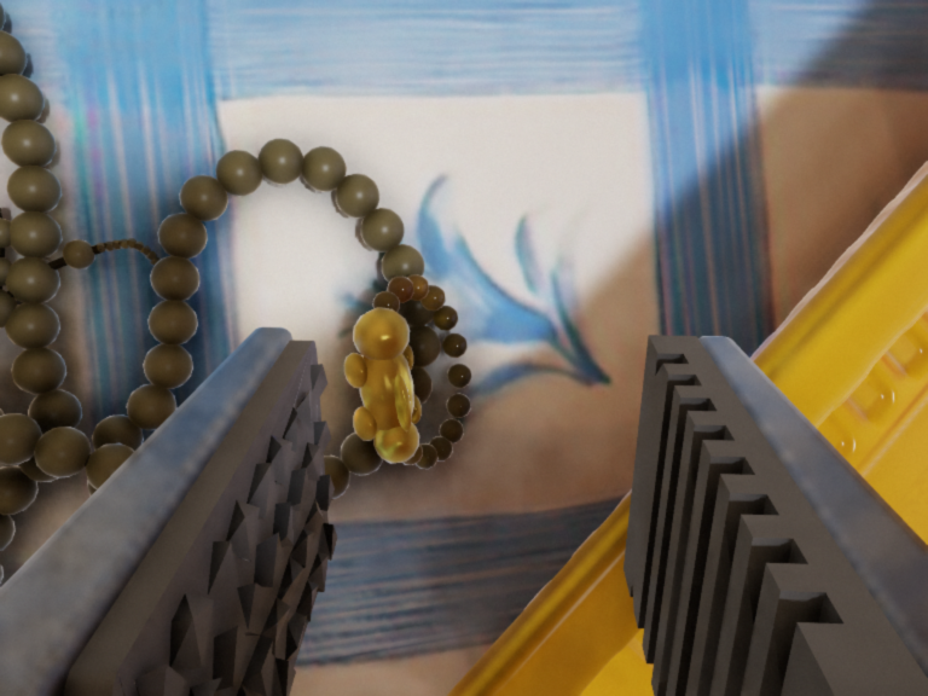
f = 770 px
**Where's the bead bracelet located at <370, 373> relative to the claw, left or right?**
left

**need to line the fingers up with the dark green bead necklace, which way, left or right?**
left

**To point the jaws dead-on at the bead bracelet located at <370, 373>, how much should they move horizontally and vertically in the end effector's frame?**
22 mm to the left and 22 mm down

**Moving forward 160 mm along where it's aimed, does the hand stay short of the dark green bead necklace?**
no

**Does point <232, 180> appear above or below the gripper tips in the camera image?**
above

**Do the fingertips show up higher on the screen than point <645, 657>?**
yes

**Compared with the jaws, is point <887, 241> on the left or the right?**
right

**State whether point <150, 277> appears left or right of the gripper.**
left

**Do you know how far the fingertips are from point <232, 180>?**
95 mm

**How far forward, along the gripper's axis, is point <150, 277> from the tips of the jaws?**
74 mm

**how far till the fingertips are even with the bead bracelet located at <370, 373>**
66 mm

